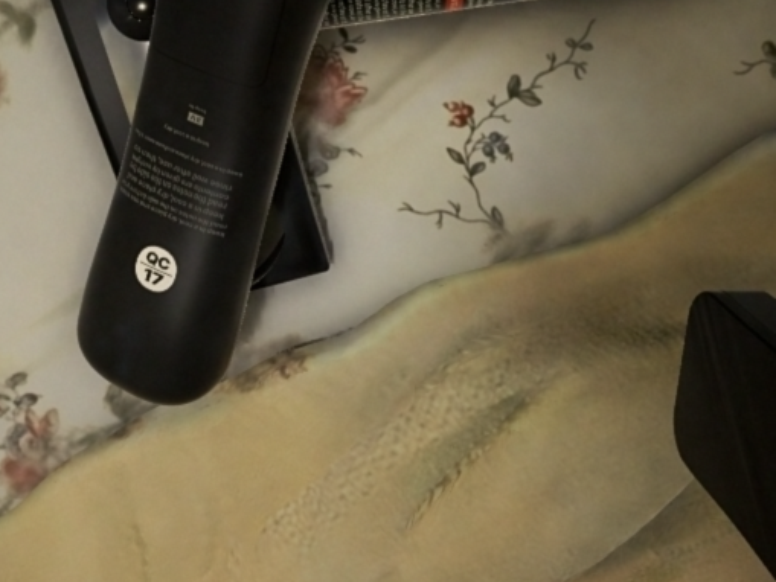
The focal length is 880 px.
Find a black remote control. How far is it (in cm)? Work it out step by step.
Position in the image: (212, 104)
Opposite edges: (149, 43), (301, 81)
Span in pixels = √((301 - 149)² + (81 - 43)²) = 157 px
Physical span ≈ 4.2 cm
Distance = focal length · physical span / span in pixels = 880 · 4.2 / 157 = 23.5 cm
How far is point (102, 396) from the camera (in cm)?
31.0
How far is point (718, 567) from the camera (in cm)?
27.4
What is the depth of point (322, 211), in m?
0.287
